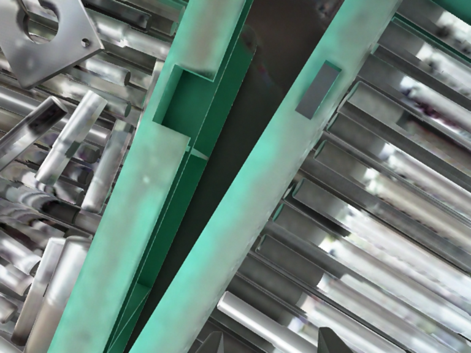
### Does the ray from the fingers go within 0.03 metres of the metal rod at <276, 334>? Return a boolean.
false

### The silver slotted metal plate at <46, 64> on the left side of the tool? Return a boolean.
true

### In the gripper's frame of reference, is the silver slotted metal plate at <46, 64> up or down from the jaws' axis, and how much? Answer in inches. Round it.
Shift 3 inches up.

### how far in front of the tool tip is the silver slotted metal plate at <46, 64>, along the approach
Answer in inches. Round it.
I'd say 4 inches.

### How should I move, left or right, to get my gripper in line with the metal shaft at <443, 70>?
It's right for the metal shaft at <443, 70>.

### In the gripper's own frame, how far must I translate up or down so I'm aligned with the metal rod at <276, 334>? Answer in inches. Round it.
Go 2 inches down.

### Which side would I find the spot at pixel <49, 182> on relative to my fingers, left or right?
Left, no doubt.

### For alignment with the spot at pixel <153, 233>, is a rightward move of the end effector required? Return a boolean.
false

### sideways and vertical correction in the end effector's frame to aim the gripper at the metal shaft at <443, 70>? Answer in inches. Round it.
You'd move 3 inches right and 3 inches up.

